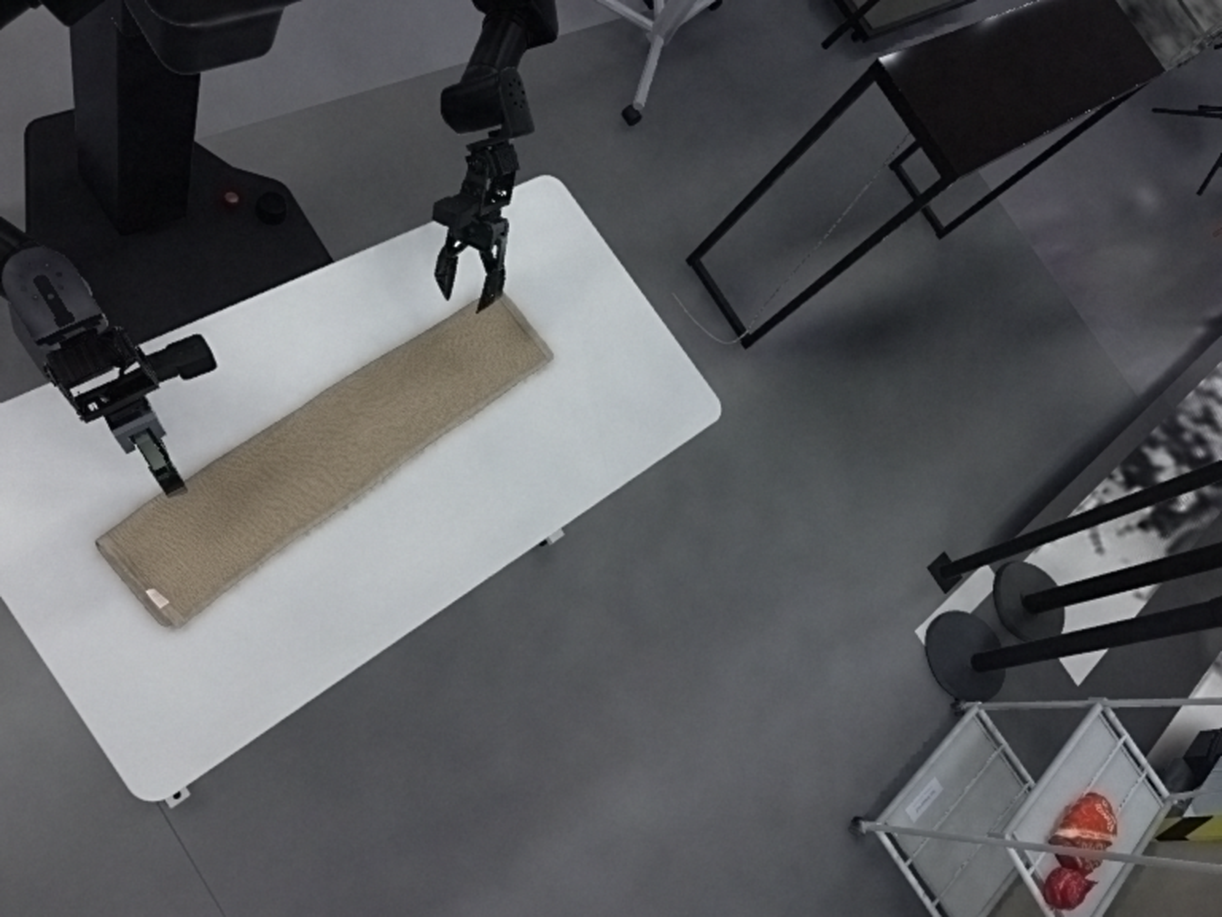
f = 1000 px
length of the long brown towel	2.6 ft
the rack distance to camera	8.9 ft
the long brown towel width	0.6 ft
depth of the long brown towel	5.7 ft
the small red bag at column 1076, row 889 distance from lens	7.4 ft
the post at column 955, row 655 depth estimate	9.8 ft
